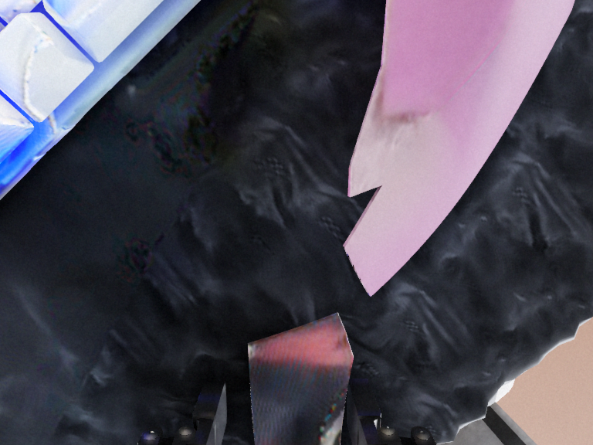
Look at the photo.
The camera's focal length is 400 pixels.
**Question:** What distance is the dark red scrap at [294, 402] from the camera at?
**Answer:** The dark red scrap at [294, 402] has a depth from the camera of 5.7 in.

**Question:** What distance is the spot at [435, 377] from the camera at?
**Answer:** The spot at [435, 377] has a depth from the camera of 6.3 in.

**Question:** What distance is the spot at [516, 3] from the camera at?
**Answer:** The spot at [516, 3] has a depth from the camera of 4.0 in.

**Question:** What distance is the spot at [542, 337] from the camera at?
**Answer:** The spot at [542, 337] has a depth from the camera of 6.4 in.

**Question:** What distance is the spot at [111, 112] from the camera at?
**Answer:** The spot at [111, 112] has a depth from the camera of 4.9 in.

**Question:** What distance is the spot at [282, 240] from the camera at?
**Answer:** The spot at [282, 240] has a depth from the camera of 5.5 in.

